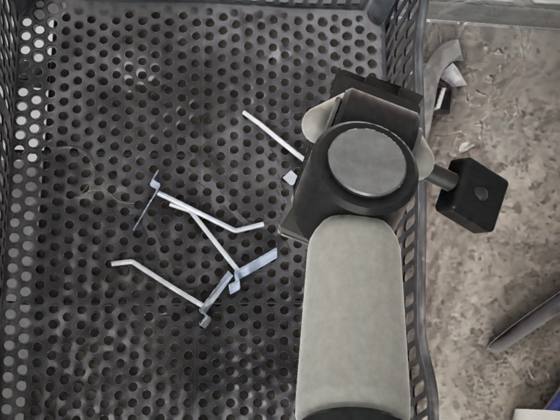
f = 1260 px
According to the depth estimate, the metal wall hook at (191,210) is one hundred twenty-one centimetres from the camera.
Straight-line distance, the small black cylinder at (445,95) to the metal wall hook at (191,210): twenty-eight centimetres.
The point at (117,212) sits one hundred twenty-two centimetres from the camera.
